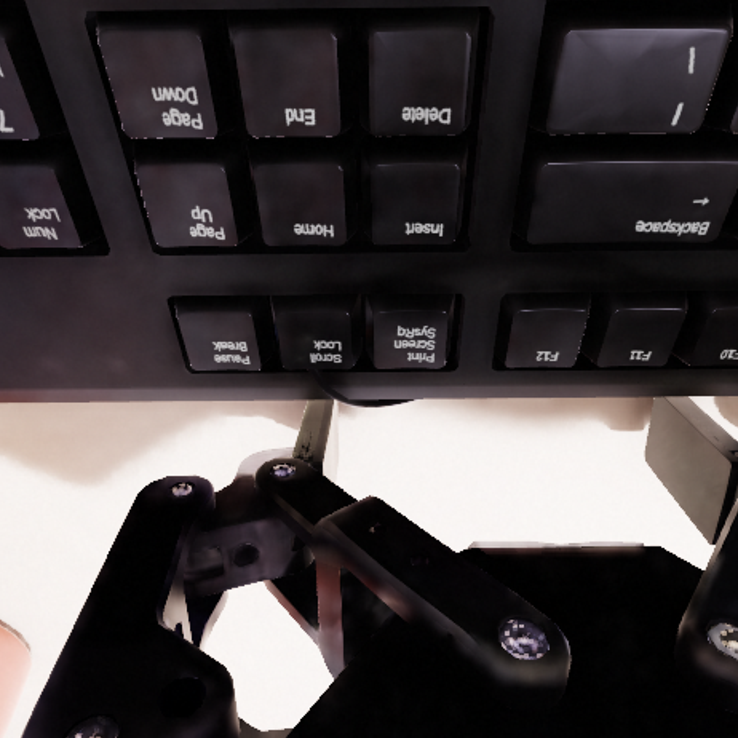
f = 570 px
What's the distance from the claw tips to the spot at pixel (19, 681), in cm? 24 cm
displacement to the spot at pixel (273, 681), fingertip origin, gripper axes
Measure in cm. 9 cm left; 19 cm down; 6 cm forward
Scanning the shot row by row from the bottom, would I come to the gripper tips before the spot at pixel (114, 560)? no
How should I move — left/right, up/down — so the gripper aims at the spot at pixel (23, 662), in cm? 19 cm left; 14 cm down
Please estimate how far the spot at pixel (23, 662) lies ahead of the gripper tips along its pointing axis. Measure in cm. 3 cm
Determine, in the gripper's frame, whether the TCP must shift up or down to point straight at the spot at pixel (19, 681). down
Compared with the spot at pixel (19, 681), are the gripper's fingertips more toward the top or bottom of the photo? top
